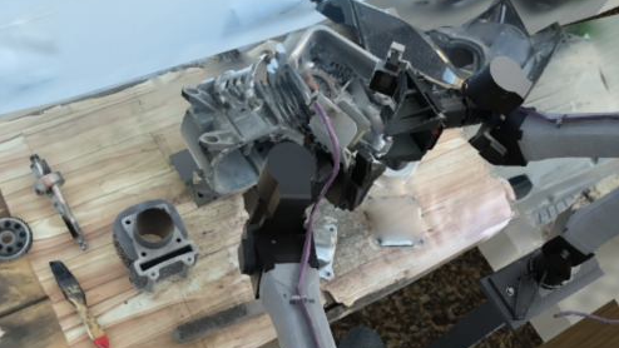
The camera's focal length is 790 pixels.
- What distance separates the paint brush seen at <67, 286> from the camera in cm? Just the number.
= 114.4
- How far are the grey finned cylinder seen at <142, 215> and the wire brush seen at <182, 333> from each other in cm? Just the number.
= 18.3
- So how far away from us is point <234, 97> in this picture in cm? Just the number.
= 118.4
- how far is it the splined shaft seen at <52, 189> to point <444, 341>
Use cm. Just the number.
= 89.9
